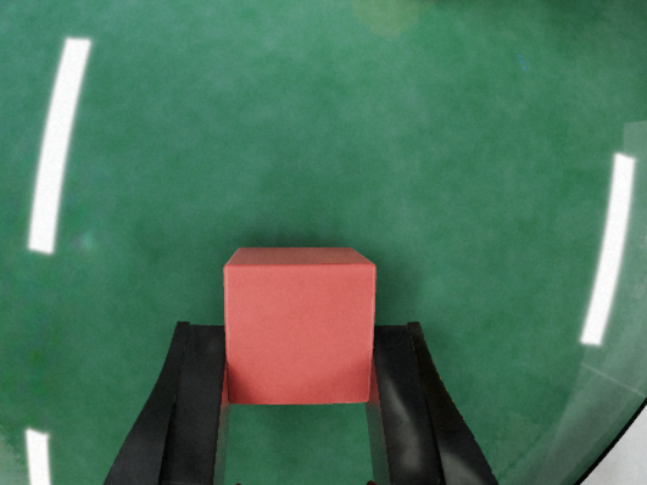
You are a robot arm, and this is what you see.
Edge to edge, the red block near 308,325 spans 35 millimetres.
The scene depth at the red block near 308,325 is 100 millimetres.
